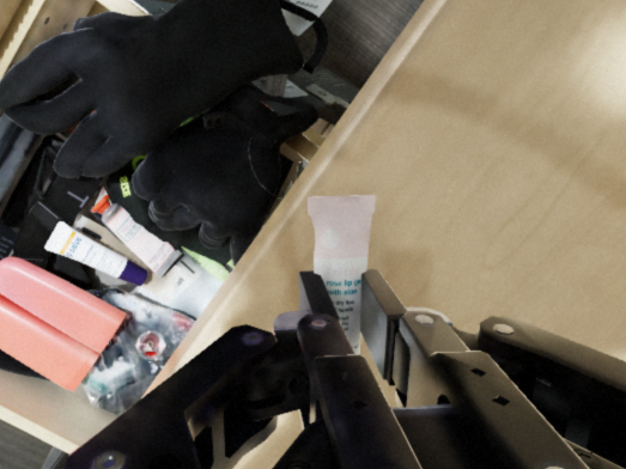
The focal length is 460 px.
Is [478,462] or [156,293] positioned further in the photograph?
[156,293]

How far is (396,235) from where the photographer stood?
8.45 inches

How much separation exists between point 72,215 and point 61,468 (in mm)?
765

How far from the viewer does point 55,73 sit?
261 millimetres

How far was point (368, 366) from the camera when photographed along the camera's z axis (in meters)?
0.098

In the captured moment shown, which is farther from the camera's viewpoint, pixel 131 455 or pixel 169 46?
pixel 169 46

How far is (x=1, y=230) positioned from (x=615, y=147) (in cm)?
42.7

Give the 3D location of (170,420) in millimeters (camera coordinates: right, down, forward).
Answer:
(-27, 35, 85)

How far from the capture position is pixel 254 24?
0.899 ft

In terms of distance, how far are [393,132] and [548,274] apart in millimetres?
104

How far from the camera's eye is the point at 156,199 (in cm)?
32.6

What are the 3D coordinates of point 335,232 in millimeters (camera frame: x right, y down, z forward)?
(7, -1, 161)

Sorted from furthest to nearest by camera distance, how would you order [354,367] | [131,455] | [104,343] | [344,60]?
[344,60] → [104,343] → [354,367] → [131,455]

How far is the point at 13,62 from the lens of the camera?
278mm

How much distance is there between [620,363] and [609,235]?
140 mm

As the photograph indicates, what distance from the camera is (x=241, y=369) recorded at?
10.5 cm

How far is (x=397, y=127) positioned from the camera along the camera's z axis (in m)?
0.199
